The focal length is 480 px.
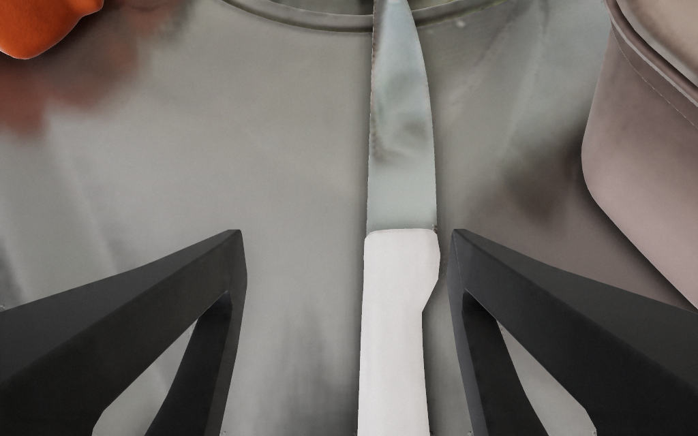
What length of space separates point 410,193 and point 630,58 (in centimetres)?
7.8

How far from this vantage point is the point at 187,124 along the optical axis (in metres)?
0.180

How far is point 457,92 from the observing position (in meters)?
0.182

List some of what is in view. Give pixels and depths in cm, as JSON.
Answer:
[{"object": "knife", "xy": [401, 410], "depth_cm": 13.2}]

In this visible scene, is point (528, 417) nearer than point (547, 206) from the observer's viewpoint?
Yes

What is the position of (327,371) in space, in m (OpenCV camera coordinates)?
(-0.007, 0.048, 0.150)

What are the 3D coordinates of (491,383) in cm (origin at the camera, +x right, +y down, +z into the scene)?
(2.5, 3.0, 8.6)

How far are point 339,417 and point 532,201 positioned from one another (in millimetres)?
96

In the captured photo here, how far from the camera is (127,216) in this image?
0.554 feet

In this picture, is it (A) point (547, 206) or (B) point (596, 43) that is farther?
(B) point (596, 43)

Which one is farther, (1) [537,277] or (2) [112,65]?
(2) [112,65]

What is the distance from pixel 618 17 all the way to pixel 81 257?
0.542ft

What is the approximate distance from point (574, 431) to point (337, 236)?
93mm

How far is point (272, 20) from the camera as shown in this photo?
0.639ft

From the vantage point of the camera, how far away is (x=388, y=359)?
0.448ft

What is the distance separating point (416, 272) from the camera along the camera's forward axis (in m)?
0.145

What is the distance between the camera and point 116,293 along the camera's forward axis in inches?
2.29

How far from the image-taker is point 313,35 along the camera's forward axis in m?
0.192
